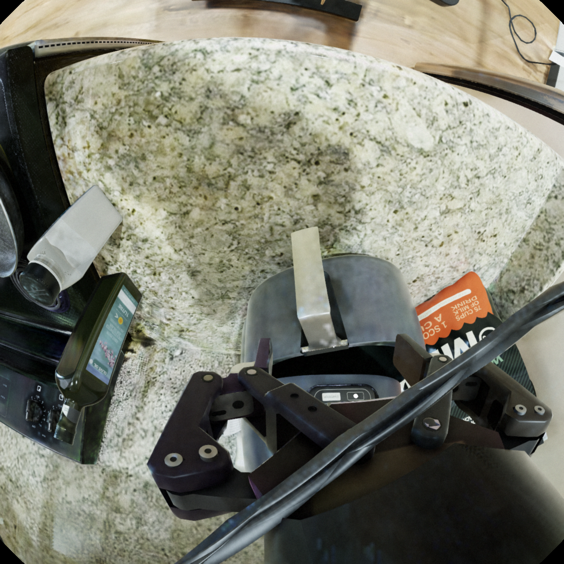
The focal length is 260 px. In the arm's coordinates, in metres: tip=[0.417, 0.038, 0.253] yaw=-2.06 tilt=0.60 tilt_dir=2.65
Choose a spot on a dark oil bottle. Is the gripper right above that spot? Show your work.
Dark oil bottle: at (89, 381)
Where the gripper would land: (309, 190)
Gap right in the picture: about -0.312 m
Gap up in the picture: about -0.163 m
Picture right, in the arm's axes = (cos(yaw), sin(yaw)) = (cos(-2.06), sin(-2.06)) = (-0.470, -0.883)
Picture up, in the arm's axes = (-sin(yaw), cos(yaw)) = (0.883, -0.470)
Move = gap right * picture right + gap up * picture up = -0.312 * (-0.470, -0.883) + (-0.163) * (0.883, -0.470) = (0.003, 0.352) m
Target = tip + move = (0.417, 0.038) + (0.003, 0.352) = (0.420, 0.390) m
Length of the move = sqrt(0.003^2 + 0.352^2) = 0.352 m
Lined up (within 0.02 m)? 0.352 >= 0.02, so no
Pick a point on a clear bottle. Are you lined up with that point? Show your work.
Clear bottle: at (77, 225)
Where the gripper would land: (309, 190)
Gap right in the picture: about -0.288 m
Gap up in the picture: about 0.014 m (measured parallel to the ground, though from here the point appears below the landing spot)
Picture right, in the arm's axes = (cos(yaw), sin(yaw)) = (cos(-2.06), sin(-2.06)) = (-0.470, -0.883)
Picture up, in the arm's axes = (-sin(yaw), cos(yaw)) = (0.883, -0.470)
Move = gap right * picture right + gap up * picture up = -0.288 * (-0.470, -0.883) + 0.014 * (0.883, -0.470) = (0.148, 0.248) m
Target = tip + move = (0.417, 0.038) + (0.148, 0.248) = (0.565, 0.286) m
Length of the move = sqrt(0.148^2 + 0.248^2) = 0.289 m
Lined up (within 0.02 m)? 0.289 >= 0.02, so no
